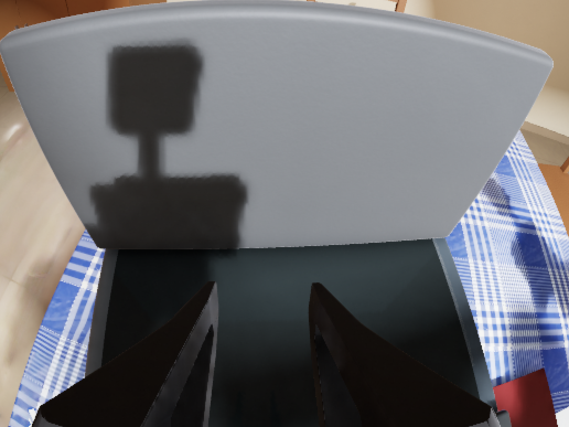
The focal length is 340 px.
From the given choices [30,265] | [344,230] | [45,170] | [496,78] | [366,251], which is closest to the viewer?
[496,78]

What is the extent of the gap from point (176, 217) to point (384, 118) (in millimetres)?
164

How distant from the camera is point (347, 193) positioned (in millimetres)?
243

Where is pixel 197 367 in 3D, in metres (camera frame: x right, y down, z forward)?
(-0.026, 0.047, 0.093)

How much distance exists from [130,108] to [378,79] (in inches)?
5.43

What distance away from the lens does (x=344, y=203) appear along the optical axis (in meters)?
0.252

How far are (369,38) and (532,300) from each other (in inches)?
20.67

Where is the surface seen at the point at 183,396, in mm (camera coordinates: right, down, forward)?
(-30, 55, 87)

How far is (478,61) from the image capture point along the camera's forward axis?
0.159 metres

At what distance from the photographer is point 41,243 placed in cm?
121.7

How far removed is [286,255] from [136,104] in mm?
181

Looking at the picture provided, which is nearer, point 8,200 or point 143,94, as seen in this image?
point 143,94

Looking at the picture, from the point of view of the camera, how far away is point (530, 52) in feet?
0.508

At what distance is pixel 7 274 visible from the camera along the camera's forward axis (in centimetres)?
110.1

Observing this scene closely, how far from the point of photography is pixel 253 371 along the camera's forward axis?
23.1cm

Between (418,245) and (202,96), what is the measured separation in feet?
0.802

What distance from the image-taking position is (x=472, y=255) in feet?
1.606

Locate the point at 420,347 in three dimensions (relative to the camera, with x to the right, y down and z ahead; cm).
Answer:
(11.3, 11.1, 24.9)

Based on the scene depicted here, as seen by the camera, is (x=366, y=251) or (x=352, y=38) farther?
(x=366, y=251)

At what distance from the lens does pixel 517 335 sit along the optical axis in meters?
0.404

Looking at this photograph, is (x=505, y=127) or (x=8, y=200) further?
(x=8, y=200)

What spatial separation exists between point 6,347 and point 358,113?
57.61 inches

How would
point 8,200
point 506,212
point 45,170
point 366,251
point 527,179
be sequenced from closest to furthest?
point 366,251
point 506,212
point 527,179
point 8,200
point 45,170
